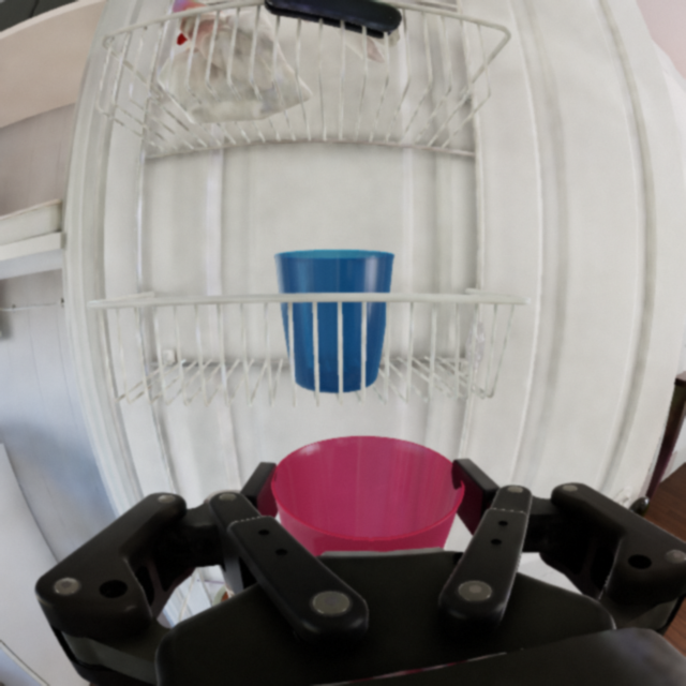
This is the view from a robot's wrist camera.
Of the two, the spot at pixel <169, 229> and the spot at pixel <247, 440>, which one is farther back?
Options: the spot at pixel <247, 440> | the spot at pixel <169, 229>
the spot at pixel <247, 440>
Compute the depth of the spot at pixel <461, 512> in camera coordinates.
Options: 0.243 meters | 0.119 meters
0.119 meters
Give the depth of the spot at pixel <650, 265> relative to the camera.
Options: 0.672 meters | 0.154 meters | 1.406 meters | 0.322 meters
0.322 meters
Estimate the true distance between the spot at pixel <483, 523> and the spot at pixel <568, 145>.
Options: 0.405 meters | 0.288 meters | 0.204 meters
0.405 meters
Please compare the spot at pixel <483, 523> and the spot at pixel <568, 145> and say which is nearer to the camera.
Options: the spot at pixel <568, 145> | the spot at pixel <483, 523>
the spot at pixel <483, 523>
